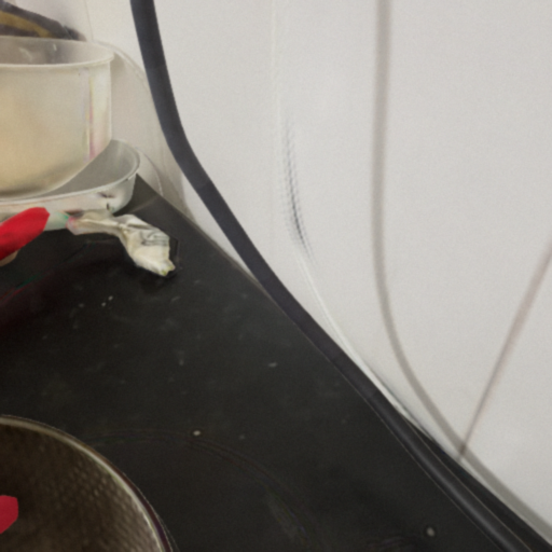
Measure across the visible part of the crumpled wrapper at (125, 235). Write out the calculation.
True span ~ 11.0 cm
Edge pixels: (78, 212), (169, 256)
Apparent span = sqrt((169 - 78)**2 + (256 - 212)**2) = 101 px
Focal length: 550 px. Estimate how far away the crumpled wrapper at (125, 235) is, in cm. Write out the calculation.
Depth = focal length * true span / apparent span = 550 * 11.0 / 101 = 59.9 cm
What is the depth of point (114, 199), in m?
0.604
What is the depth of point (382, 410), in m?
0.354
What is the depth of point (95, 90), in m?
0.575
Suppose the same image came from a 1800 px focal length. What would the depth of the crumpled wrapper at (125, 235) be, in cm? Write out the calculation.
Depth = focal length * true span / apparent span = 1800 * 11.0 / 101 = 196.0 cm
